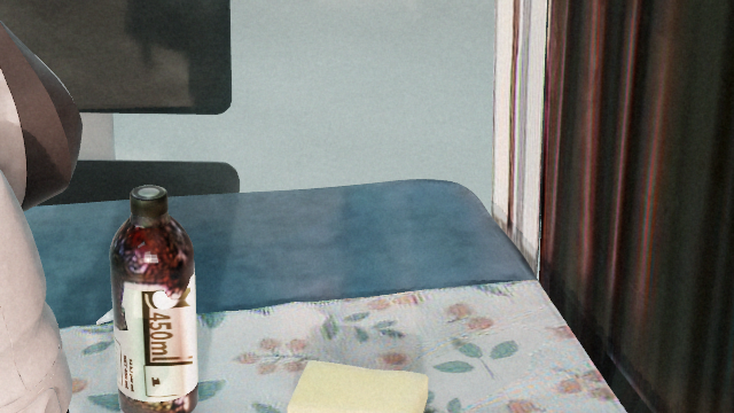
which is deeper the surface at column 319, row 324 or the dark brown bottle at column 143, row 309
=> surface at column 319, row 324
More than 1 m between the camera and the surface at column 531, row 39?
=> Yep
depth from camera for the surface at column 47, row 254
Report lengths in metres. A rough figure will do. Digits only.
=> 1.4
